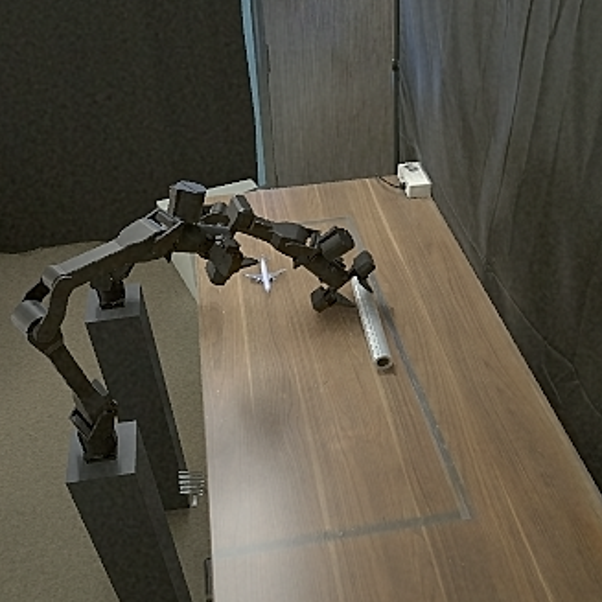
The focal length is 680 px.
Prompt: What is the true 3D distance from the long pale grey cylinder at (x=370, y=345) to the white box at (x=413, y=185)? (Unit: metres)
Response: 0.71 metres

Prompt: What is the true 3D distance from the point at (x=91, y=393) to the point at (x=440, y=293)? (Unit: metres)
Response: 0.91 metres

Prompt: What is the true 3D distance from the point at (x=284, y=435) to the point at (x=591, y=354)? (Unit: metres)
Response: 0.63 metres

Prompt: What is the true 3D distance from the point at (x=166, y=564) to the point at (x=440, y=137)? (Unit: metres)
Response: 1.34 metres

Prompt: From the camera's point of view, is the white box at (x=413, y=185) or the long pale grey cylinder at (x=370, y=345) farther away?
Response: the white box

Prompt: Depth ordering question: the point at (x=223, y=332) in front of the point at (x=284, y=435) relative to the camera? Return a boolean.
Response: false

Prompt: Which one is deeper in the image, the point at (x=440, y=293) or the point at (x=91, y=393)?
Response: the point at (x=440, y=293)

